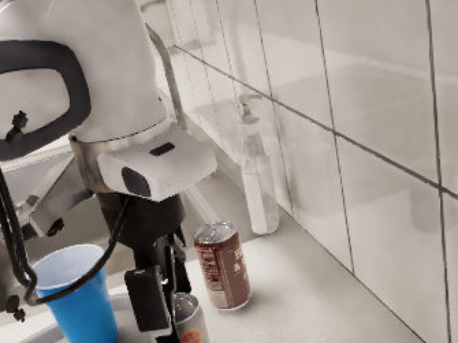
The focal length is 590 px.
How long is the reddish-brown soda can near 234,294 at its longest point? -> 0.115 meters
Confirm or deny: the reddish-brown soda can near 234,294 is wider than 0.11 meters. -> no
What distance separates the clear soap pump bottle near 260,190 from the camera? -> 0.871 meters
